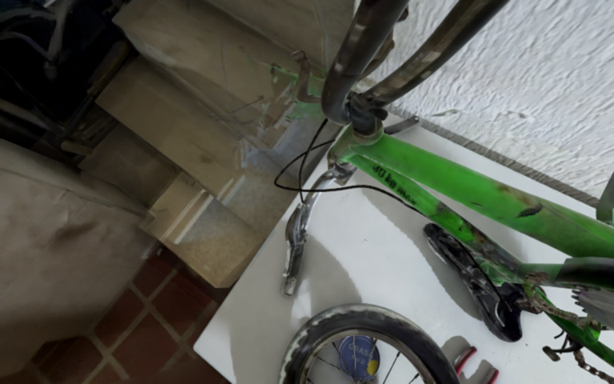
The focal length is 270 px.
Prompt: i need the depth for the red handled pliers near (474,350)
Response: ~470 millimeters

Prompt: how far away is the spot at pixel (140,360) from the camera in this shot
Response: ~1356 millimeters

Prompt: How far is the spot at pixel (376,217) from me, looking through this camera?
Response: ~573 millimeters

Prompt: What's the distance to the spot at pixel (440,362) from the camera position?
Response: ~395 millimeters

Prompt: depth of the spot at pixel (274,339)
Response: ~513 millimeters

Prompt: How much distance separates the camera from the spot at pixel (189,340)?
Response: ~1367 millimeters

